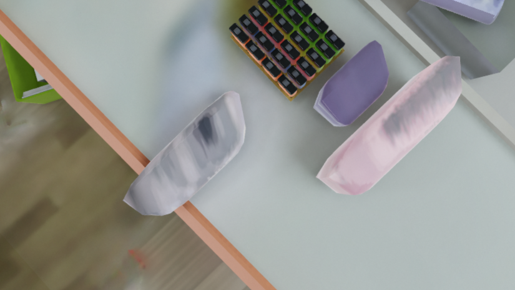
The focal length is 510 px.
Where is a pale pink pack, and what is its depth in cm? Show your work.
Position in the image: (354, 175)
Opposite edges: (332, 189), (460, 67)
Size in the image = √((460 − 332)² + (189 − 67)²) = 177 px
True size ≈ 16.4 cm
Distance from the camera = focal length × true size / size in the image = 510 × 16.4 / 177 = 47.3 cm
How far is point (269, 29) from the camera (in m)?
0.49
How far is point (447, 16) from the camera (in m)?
0.53
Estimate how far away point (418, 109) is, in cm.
46.1
